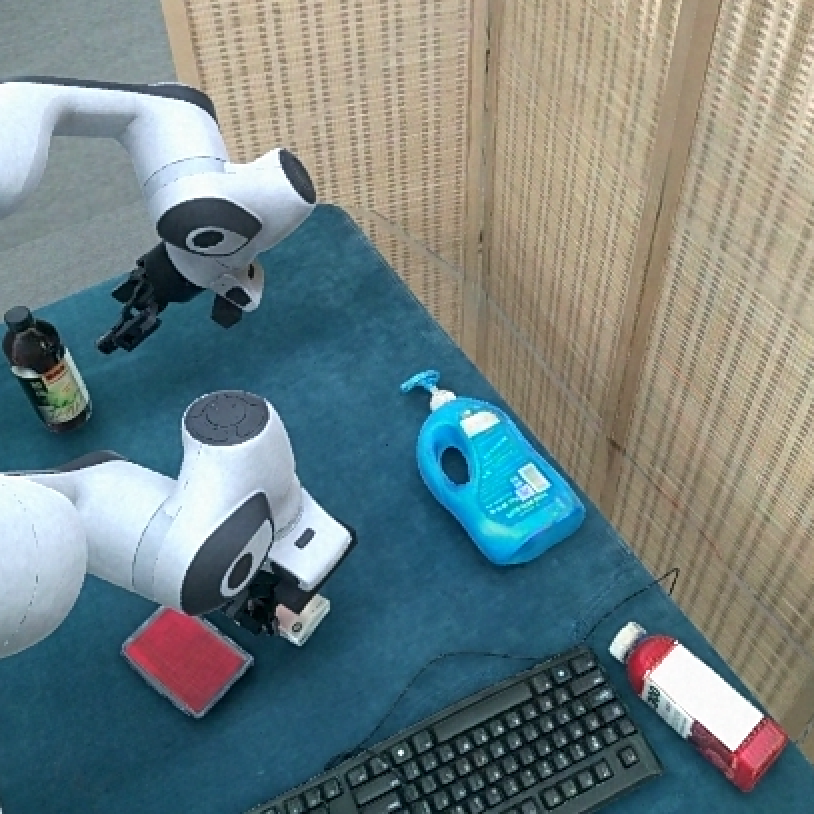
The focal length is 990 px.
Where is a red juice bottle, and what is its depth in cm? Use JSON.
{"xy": [727, 719], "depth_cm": 97.1}
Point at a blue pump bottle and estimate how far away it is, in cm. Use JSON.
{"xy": [513, 515], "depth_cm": 112.3}
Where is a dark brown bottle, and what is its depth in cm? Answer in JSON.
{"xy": [71, 409], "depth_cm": 125.4}
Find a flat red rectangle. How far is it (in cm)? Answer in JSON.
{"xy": [183, 647], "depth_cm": 107.5}
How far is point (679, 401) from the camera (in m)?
1.445
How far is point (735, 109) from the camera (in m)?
1.104
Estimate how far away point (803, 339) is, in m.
1.165
